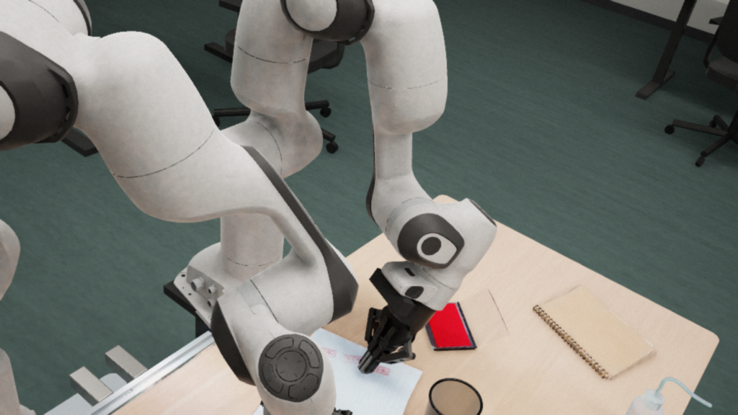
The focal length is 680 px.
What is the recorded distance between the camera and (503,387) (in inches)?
48.48

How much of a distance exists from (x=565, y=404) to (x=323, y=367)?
659mm

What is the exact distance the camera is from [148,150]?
2.007 ft

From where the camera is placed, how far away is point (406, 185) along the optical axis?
1105mm

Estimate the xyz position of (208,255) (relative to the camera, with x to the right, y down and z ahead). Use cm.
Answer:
(-29.4, 8.8, 125.3)

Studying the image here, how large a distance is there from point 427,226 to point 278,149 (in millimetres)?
262

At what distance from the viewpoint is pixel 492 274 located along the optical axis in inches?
58.96

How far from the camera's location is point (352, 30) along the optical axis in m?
0.848

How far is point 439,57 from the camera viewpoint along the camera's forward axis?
89.9 cm

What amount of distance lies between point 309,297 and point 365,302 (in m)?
0.583

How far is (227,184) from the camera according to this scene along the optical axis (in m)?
0.672

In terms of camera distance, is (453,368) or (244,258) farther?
(453,368)

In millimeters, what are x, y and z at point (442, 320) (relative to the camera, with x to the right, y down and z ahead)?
(144, 223, 1340)

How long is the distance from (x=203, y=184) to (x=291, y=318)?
0.211m

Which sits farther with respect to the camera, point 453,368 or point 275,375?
point 453,368

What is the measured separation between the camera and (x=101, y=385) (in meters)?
1.152

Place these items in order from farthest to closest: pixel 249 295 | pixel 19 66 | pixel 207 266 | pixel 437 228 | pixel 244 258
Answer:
pixel 207 266 > pixel 244 258 > pixel 437 228 > pixel 249 295 > pixel 19 66
